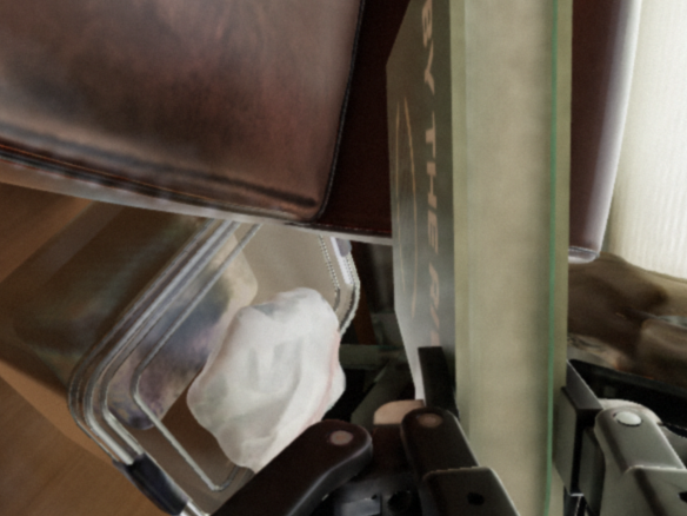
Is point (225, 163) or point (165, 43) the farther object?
point (225, 163)

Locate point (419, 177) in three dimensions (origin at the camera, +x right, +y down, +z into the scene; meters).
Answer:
(0.026, -0.028, 0.196)

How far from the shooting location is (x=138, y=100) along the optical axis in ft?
0.937

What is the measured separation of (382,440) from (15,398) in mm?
812

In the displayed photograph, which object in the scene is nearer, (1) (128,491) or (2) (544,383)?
(2) (544,383)

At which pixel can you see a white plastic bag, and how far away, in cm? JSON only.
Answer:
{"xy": [252, 377], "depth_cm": 61.5}

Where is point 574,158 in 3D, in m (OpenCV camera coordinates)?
(0.177, -0.076, 0.432)

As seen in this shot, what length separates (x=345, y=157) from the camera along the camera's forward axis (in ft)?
1.669

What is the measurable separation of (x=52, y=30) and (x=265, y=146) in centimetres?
15.8

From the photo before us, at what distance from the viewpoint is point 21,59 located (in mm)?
235

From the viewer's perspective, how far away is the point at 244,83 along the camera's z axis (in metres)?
0.340

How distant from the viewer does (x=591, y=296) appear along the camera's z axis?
1.012 m

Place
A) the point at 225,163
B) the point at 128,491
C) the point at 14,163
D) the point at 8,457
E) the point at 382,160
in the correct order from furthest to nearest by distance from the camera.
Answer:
the point at 128,491, the point at 8,457, the point at 382,160, the point at 225,163, the point at 14,163

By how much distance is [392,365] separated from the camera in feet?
3.579

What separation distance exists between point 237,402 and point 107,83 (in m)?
0.420

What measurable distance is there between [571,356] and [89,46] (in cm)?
143.1

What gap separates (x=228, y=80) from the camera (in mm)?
329

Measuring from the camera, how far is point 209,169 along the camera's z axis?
0.347 m
